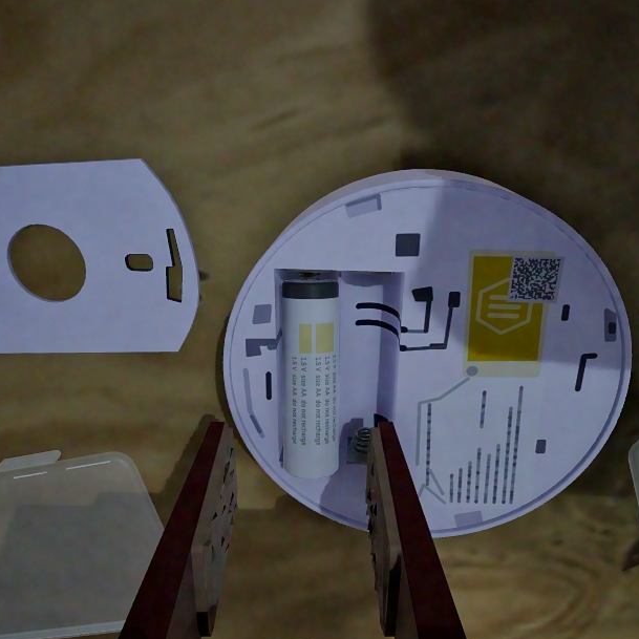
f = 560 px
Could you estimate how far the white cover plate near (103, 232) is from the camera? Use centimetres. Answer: 16.8
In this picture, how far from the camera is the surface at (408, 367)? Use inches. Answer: 5.4
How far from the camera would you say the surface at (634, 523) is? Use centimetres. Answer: 19.6
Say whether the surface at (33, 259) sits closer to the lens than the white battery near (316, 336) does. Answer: no
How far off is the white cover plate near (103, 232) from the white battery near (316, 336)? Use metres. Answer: 0.080
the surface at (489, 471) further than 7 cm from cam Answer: yes
